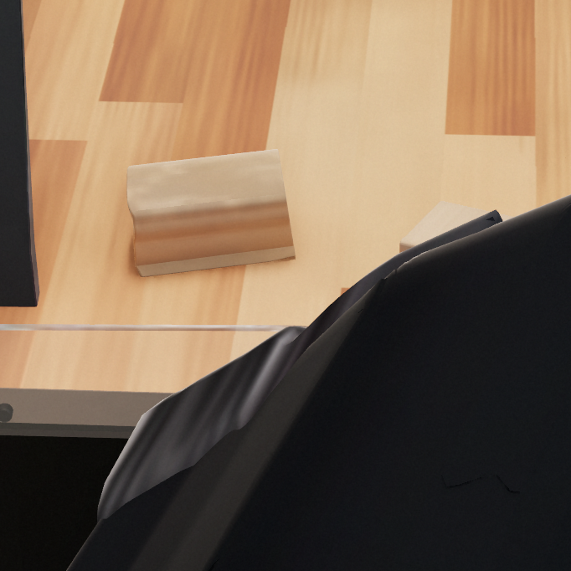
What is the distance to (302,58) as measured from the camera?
1165mm

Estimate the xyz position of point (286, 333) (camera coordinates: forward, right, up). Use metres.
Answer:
(0.813, 0.000, -0.012)

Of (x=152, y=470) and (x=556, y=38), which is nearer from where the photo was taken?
(x=152, y=470)

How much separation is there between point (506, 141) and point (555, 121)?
0.073 feet

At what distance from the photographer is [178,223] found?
1020 mm

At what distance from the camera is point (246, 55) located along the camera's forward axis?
1.167m

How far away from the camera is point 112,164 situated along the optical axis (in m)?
1.094

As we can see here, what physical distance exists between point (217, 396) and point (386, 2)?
16.50 inches

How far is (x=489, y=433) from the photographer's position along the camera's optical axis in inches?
29.64

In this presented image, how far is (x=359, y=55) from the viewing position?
1.167m

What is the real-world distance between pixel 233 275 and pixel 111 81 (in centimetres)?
14.8

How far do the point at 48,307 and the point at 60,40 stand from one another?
0.194 metres

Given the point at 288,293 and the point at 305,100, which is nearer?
the point at 288,293

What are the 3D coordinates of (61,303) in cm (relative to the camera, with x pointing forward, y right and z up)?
(101.2, -6.8, -0.5)

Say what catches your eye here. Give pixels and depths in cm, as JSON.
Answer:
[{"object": "rounded long wooden block", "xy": [207, 216], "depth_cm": 102.1}]

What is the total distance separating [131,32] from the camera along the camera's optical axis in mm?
1186

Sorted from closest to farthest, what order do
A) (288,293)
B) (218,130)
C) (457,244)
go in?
1. (457,244)
2. (288,293)
3. (218,130)

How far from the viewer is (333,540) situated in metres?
0.744
